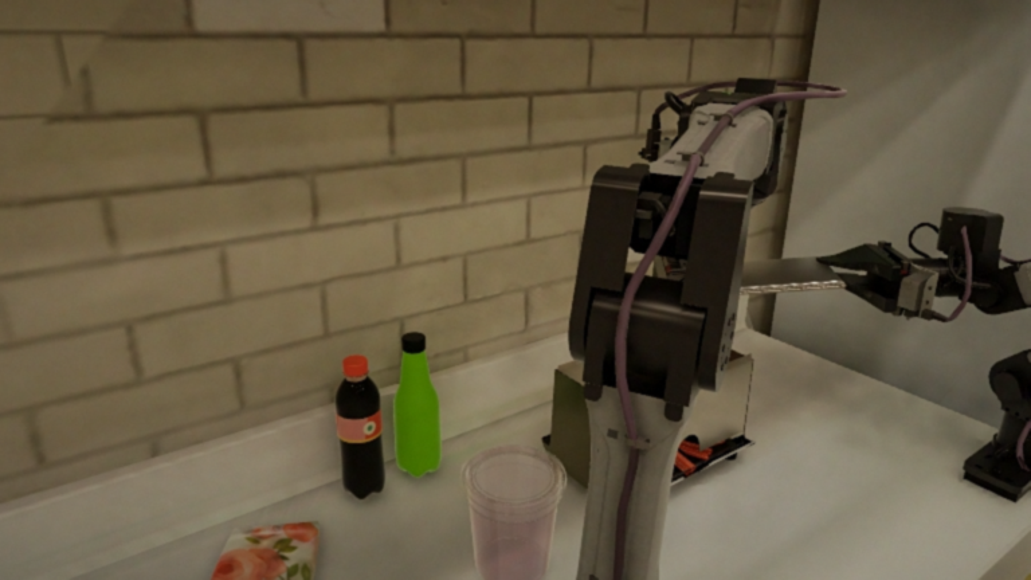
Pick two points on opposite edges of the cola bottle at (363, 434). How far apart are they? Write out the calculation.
Physical span ≈ 5.1 cm
Opposite edges: (338, 436), (381, 433)
Span in pixels = √((381 − 338)² + (436 − 433)²) = 43 px
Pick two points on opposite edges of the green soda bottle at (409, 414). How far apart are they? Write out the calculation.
Physical span ≈ 5.9 cm
Opposite edges: (393, 415), (440, 413)
Span in pixels = √((440 − 393)² + (415 − 413)²) = 47 px
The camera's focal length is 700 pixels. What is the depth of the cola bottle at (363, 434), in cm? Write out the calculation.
Depth = focal length × physical span / span in pixels = 700 × 5.1 / 43 = 83.0 cm
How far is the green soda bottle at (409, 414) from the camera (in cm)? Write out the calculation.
Depth = focal length × physical span / span in pixels = 700 × 5.9 / 47 = 87.9 cm
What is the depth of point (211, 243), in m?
0.761
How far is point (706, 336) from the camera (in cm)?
39.3
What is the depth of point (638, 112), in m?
1.081
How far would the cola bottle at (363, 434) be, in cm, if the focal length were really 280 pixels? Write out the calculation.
Depth = focal length × physical span / span in pixels = 280 × 5.1 / 43 = 33.2 cm
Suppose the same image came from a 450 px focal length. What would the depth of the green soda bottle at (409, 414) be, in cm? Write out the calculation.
Depth = focal length × physical span / span in pixels = 450 × 5.9 / 47 = 56.5 cm
